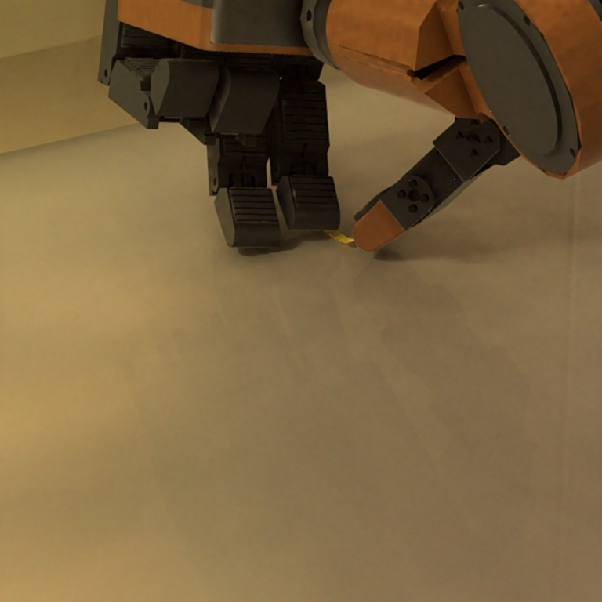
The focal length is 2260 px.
Pixel (324, 16) sits 89 centimetres from the camera.
The range from the camera to pixel (294, 52) is 91 centimetres.
In this image, the depth of pixel (461, 5) is roughly 78 centimetres.
The camera sees pixel (217, 178) at a depth of 107 centimetres.
In camera coordinates, pixel (135, 112) has a depth of 100 centimetres.
Pixel (592, 89) lies at roughly 74 centimetres from the camera.
Pixel (328, 182) appears at a camera distance of 107 centimetres.
